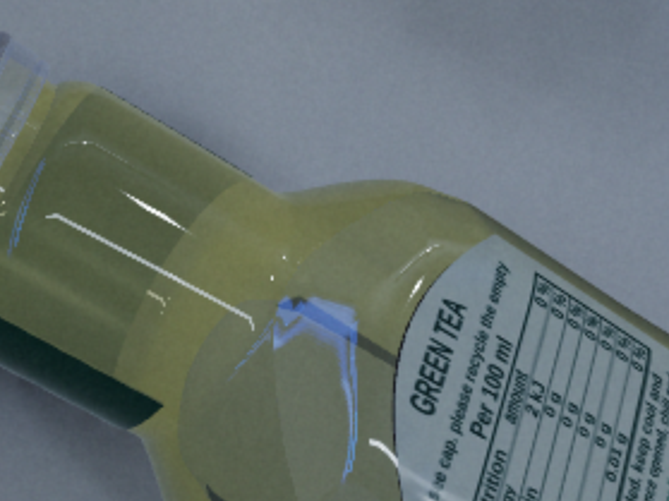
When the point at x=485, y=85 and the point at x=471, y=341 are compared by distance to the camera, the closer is the point at x=471, y=341.
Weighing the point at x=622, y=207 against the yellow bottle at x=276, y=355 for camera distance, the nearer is the yellow bottle at x=276, y=355.
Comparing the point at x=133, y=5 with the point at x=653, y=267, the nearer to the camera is the point at x=133, y=5.
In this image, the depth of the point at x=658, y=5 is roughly 27 centimeters.
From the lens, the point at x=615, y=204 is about 25 centimeters away.
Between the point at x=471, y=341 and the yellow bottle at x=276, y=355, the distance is 3 centimeters.
